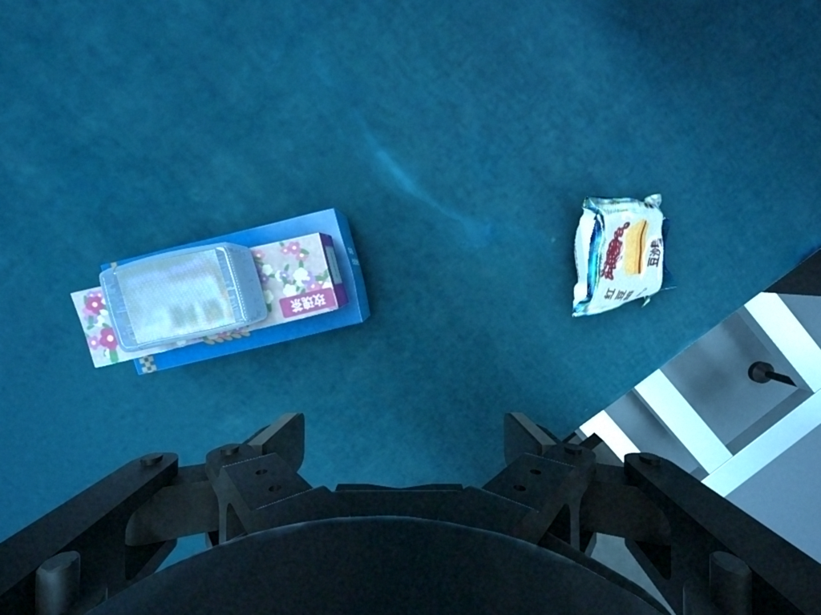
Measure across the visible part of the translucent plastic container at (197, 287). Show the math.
Physical size ≈ 5.6 cm
Opposite edges: (172, 251), (193, 337)
Size in pixels = √((193 - 172)² + (337 - 251)²) = 89 px
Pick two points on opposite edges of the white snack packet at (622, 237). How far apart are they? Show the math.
Physical size ≈ 9.3 cm
Opposite edges: (621, 197), (624, 303)
Size in pixels = √((624 - 621)² + (303 - 197)²) = 106 px
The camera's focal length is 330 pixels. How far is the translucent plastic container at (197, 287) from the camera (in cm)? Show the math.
Depth = focal length · physical size / size in pixels = 330 · 5.6 / 89 = 20.8 cm
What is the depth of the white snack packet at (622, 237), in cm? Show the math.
Depth = focal length · physical size / size in pixels = 330 · 9.3 / 106 = 29.0 cm
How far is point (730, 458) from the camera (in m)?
0.909
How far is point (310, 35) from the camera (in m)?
0.305
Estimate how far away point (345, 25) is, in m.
0.304
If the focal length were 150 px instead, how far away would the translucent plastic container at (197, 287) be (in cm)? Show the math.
Depth = focal length · physical size / size in pixels = 150 · 5.6 / 89 = 9.4 cm
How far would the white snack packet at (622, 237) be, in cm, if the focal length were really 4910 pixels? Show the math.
Depth = focal length · physical size / size in pixels = 4910 · 9.3 / 106 = 430.8 cm
